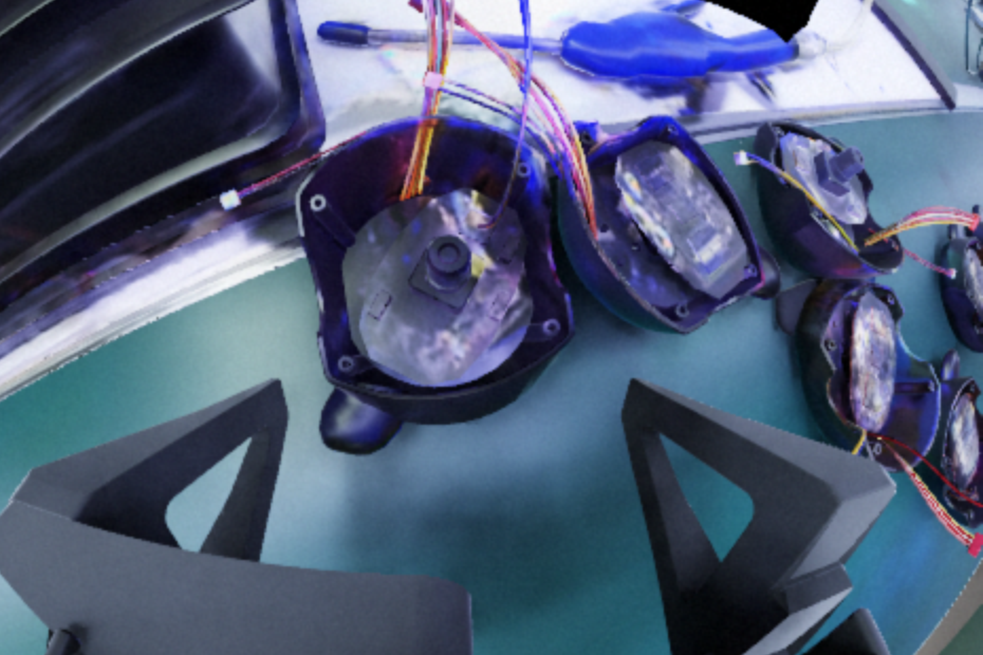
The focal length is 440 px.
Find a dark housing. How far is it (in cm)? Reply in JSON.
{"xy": [814, 246], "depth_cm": 13.5}
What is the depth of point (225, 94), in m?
0.09
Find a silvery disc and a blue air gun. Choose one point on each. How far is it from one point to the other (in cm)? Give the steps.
Silvery disc: pixel (430, 290), depth ≈ 12.7 cm
Blue air gun: pixel (681, 39), depth ≈ 15.2 cm
Gap across the image ≈ 17.1 cm
Depth gap = 15.2 - 12.7 = 2.5 cm
Distance = sqrt(gap across the image^2 + depth gap^2) = sqrt(17.1^2 + 2.5^2) = 17.3 cm
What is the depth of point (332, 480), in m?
0.15
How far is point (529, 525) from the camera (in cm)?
15.3
